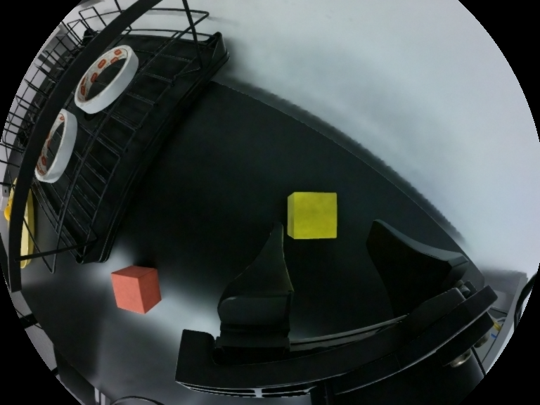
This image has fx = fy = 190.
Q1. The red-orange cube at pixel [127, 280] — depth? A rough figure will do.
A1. The red-orange cube at pixel [127, 280] has a depth from the camera of 12 cm.

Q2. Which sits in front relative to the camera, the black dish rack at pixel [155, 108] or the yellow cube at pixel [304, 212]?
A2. The nearer to the camera, of the black dish rack at pixel [155, 108] and the yellow cube at pixel [304, 212], is the yellow cube.

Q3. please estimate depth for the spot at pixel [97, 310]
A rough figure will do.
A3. The spot at pixel [97, 310] sits 15 cm from the camera.

